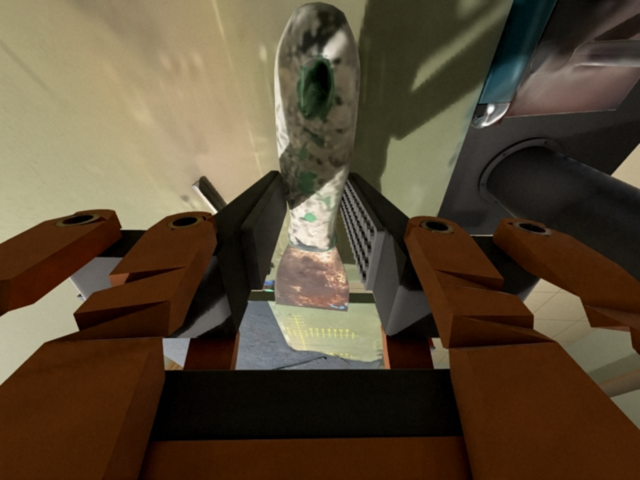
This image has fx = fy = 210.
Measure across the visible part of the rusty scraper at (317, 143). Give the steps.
True span ~ 18.5 cm
Endpoints: (317, 2), (317, 308)
Span in the image = 308 - 2 = 306 px
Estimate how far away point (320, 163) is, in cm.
8.3
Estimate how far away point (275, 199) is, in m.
0.077
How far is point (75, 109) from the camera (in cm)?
14.6
